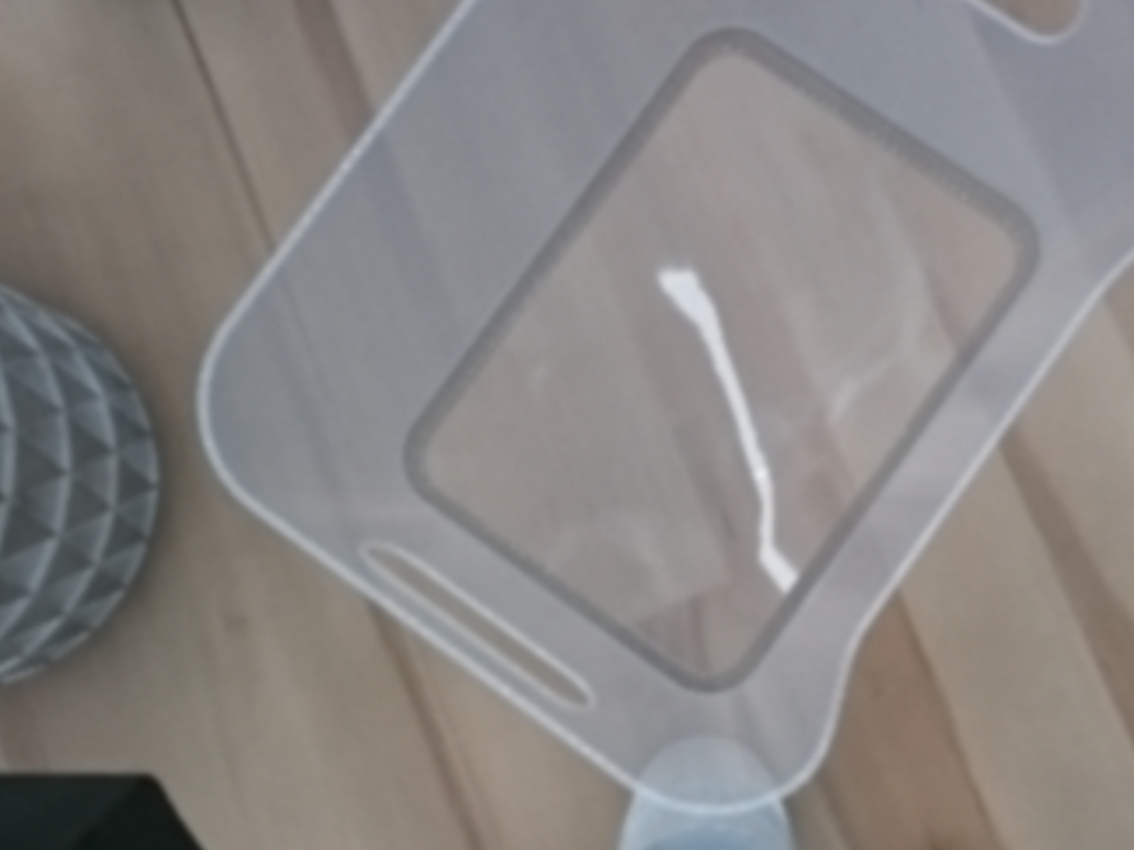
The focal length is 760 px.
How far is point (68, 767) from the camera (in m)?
0.226
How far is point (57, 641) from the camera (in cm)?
21.5
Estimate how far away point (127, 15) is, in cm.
23.9
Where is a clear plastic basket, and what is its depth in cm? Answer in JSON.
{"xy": [533, 351], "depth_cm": 22.7}
